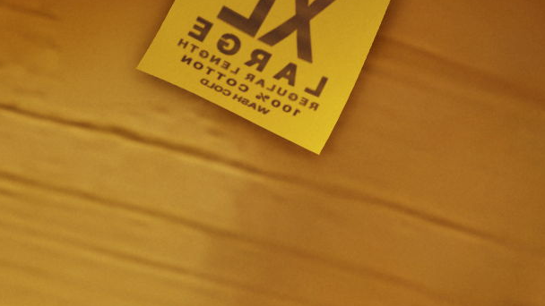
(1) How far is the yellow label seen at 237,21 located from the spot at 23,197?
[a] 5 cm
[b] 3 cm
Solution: a
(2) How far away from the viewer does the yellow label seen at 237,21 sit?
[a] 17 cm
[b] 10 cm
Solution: a
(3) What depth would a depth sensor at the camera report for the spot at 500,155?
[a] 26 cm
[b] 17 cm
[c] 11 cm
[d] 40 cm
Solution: b
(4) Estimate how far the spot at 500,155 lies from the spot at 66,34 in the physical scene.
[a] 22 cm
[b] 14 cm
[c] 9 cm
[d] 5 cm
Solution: c
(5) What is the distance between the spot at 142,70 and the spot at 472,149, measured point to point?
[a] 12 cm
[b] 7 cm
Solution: b
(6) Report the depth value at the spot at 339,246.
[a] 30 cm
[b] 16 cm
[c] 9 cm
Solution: b
